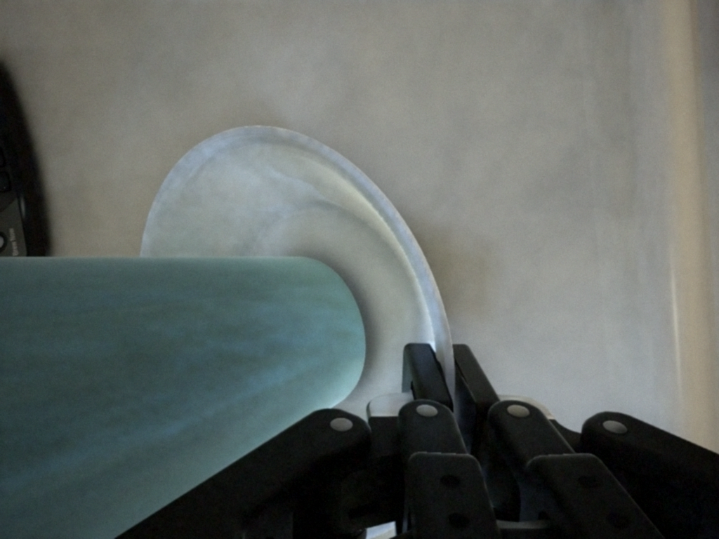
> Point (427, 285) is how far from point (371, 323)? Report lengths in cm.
About 5.8 cm.
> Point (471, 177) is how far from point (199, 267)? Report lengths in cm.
About 9.3 cm.
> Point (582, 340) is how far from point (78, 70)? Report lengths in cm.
About 28.0 cm.
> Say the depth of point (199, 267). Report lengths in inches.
About 6.4 in.
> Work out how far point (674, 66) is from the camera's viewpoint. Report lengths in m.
About 0.159 m.
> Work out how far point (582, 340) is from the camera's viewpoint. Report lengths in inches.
About 7.4 in.
